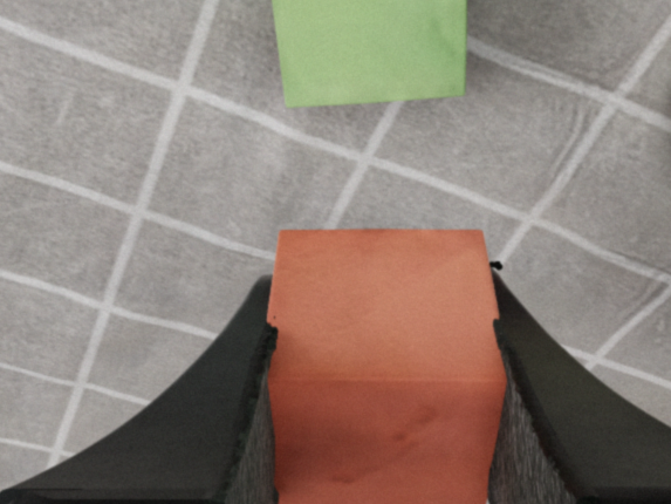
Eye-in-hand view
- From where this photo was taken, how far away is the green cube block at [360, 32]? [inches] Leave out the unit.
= 5.7
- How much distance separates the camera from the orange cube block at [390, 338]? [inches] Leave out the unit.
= 4.7
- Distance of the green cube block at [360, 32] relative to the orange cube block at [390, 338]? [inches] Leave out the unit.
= 2.3
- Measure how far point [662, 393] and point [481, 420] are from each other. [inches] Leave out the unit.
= 6.5
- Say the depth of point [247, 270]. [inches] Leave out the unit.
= 8.9
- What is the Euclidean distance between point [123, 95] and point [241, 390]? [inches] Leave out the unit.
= 4.4
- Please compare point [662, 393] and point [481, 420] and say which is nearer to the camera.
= point [481, 420]
